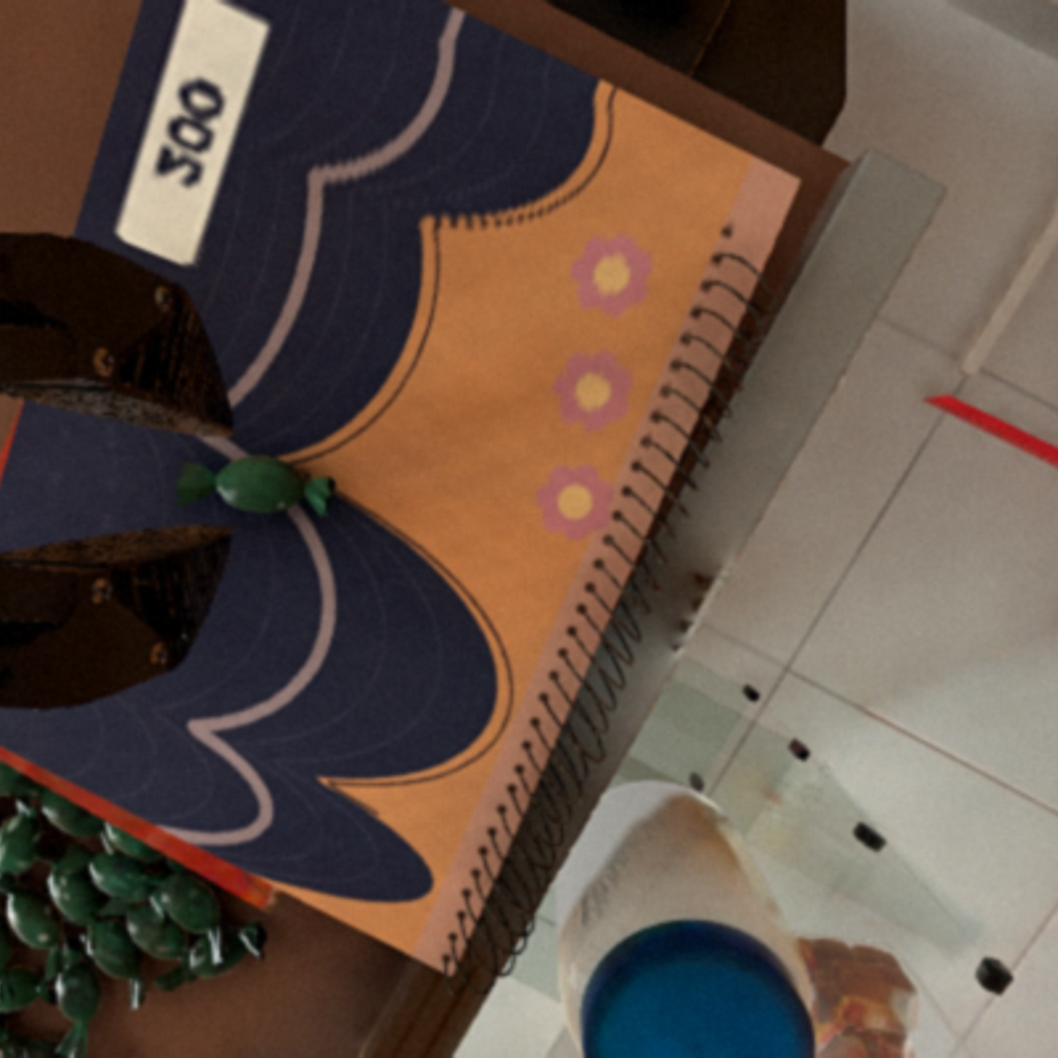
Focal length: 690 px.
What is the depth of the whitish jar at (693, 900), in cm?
41.1
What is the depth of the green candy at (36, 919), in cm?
28.4
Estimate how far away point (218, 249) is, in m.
0.21
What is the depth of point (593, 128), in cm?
19.9
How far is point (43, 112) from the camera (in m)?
0.25
